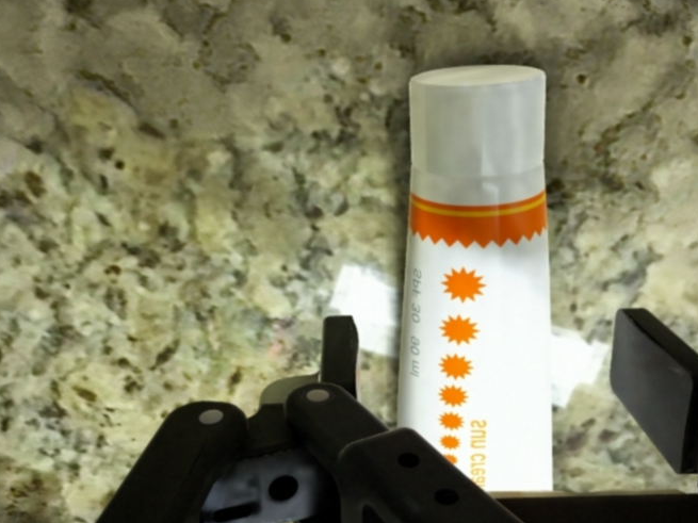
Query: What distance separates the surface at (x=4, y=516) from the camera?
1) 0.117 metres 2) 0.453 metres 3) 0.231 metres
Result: 3
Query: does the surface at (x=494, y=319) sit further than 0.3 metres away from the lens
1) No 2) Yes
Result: 1
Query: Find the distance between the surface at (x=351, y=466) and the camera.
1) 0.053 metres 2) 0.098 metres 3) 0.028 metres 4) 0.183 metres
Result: 2
